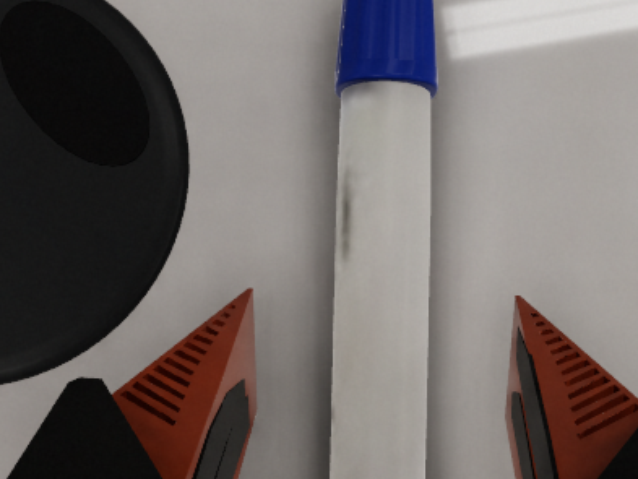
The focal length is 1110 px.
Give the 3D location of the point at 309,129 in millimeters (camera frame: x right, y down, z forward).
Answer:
(-2, -23, 234)

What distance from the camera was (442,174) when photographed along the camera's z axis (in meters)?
0.232

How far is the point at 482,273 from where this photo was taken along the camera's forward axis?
229 millimetres

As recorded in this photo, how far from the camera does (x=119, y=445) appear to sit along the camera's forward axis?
0.482 ft

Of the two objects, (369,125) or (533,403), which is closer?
(533,403)

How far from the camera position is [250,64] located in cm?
23.6

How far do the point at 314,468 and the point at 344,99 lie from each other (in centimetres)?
7.4

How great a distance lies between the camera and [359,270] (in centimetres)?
21.0

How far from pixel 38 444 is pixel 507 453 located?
108mm

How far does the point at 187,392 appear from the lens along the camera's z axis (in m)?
0.168

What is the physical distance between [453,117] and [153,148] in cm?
6.3

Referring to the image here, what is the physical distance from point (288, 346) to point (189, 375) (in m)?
0.057

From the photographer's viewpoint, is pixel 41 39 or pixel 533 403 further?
pixel 41 39

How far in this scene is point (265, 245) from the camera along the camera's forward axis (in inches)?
9.05

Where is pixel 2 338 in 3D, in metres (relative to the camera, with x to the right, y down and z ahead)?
(-0.064, 0.020, 0.224)

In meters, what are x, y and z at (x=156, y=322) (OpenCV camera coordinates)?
(-0.033, 0.017, 0.227)

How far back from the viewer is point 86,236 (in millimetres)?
227

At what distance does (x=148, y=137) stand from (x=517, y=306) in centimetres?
8.6

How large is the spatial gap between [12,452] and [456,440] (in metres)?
0.089

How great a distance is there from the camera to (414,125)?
0.704 feet
